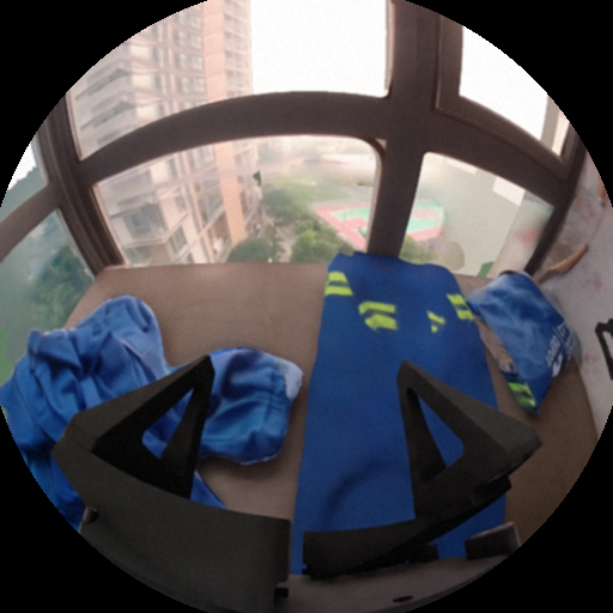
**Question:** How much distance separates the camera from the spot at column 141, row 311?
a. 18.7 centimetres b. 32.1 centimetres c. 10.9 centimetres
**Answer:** b.

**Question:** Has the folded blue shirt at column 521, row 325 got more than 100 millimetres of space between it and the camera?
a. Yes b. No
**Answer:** a.

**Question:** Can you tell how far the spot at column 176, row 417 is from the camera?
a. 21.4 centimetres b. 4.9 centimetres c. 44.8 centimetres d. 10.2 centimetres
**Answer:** a.

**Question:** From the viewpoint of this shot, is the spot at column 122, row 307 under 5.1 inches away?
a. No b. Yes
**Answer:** a.

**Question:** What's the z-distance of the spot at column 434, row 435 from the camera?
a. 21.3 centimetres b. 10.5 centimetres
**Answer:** a.

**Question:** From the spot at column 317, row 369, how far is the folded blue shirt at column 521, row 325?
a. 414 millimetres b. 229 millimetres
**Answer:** a.

